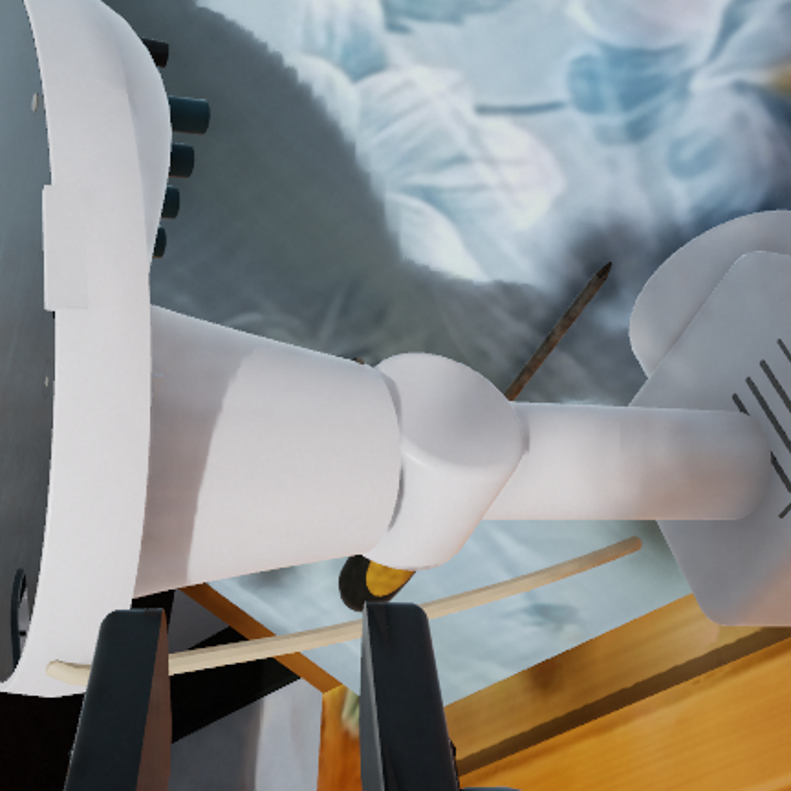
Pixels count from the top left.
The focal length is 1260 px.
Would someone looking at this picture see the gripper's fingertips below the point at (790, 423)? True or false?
True.
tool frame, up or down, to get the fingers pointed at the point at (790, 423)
Down.
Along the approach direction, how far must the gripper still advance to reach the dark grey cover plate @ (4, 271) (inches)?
8.4 inches.
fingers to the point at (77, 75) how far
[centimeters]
21.6 centimeters.
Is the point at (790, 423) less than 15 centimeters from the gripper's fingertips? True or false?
False.
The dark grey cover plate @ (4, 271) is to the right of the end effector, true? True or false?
False.
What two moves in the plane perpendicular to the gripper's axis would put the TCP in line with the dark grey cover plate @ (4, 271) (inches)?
Left 2.9 inches, down 1.1 inches.
